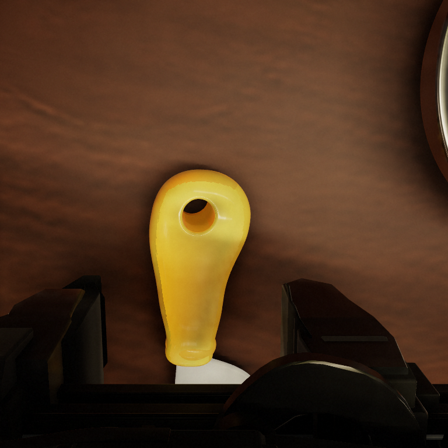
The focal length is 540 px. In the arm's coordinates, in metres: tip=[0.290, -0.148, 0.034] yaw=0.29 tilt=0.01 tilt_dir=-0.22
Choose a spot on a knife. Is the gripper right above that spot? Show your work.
Knife: at (188, 263)
Spot straight below the gripper: (197, 309)
Gap right in the picture ≈ -0.002 m
Gap up in the picture ≈ 0.012 m
Picture right, in the arm's axes = (cos(yaw), sin(yaw)) = (cos(0.29), sin(0.29)) = (0.958, 0.286)
Picture up, in the arm's axes = (-sin(yaw), cos(yaw)) = (-0.286, 0.958)
Move = gap right · picture right + gap up · picture up = -0.002 · (0.958, 0.286) + 0.012 · (-0.286, 0.958) = (-0.005, 0.011) m
Target = tip + move = (0.290, -0.148) + (-0.005, 0.011) = (0.285, -0.137) m
Length of the move = √((-0.005)² + 0.011²) = 0.012 m
Lined up (within 0.02 m)? 0.012 < 0.02, so yes
